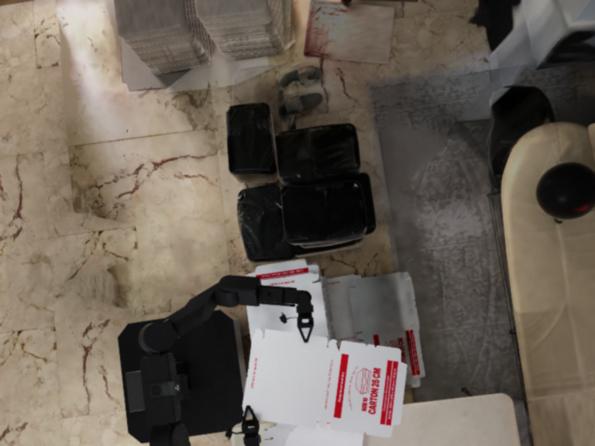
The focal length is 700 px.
how far away is the flat cardboard carton near (302, 373) from the camera in this shot
A rough figure will do.
Answer:
About 2.9 meters
how far away is the flat rectangular sheet near (372, 36) from the camera in this shot
A rough figure will do.
Answer:
About 4.0 meters
how far away is the spot at pixel (553, 187) from the camera in this shot
A rough figure will do.
Answer:
About 3.2 meters
how far away is the spot at pixel (154, 44) from the camera in this shot
A rough figure will do.
Answer:
About 3.6 meters
